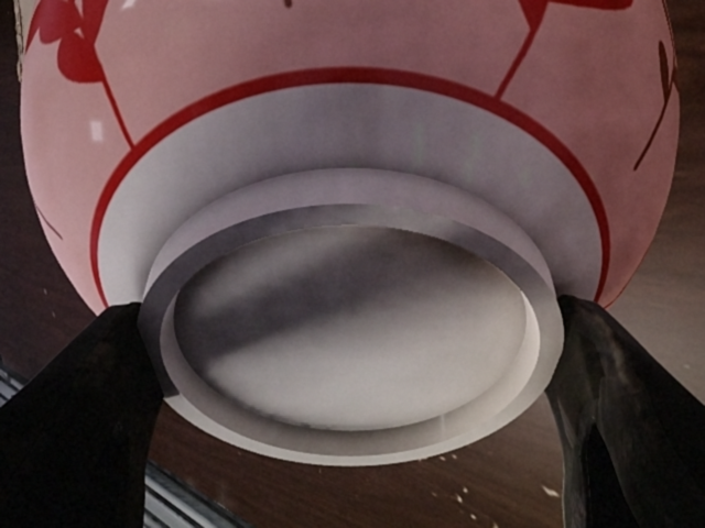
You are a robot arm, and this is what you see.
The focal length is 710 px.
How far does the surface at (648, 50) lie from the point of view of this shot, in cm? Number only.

9.2

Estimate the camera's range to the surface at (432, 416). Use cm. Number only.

11.1

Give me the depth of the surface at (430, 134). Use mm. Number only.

79

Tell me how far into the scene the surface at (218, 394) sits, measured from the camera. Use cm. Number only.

10.7

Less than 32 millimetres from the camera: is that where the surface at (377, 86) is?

no

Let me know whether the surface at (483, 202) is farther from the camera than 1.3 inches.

yes

